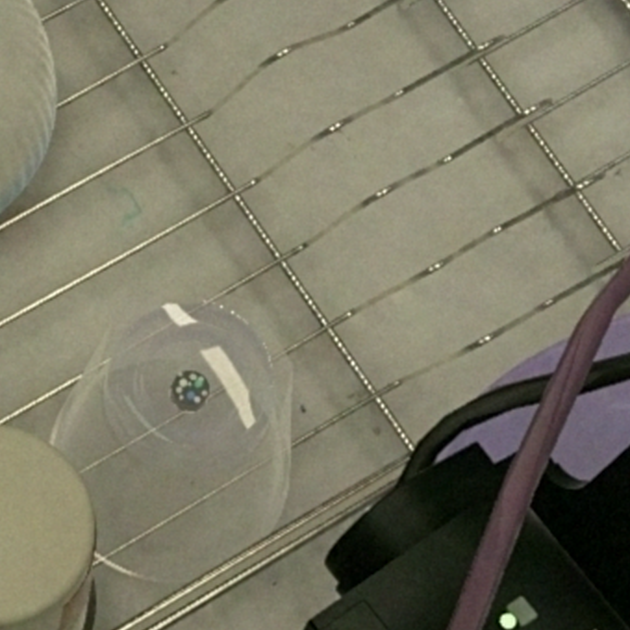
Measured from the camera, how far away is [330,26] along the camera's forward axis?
1.251m

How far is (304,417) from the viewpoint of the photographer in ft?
3.908

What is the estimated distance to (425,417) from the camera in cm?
119.8

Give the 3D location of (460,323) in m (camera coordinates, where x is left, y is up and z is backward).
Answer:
(-0.051, -0.003, -1.214)

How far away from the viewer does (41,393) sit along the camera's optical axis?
118.0 cm

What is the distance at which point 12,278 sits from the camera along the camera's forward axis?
1.195m

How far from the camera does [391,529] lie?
0.713 meters

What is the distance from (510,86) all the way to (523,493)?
587mm

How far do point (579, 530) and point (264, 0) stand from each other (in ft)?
1.773

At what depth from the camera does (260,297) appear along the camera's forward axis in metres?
1.206

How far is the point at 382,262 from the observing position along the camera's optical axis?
1218mm

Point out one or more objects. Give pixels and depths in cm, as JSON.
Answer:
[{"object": "metal wire dish rack", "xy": [252, 564], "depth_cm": 106.3}]

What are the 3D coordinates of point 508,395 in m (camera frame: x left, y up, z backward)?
(-0.041, -0.017, -0.725)

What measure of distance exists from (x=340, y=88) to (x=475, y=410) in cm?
52.8

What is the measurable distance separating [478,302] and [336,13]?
12.2 cm
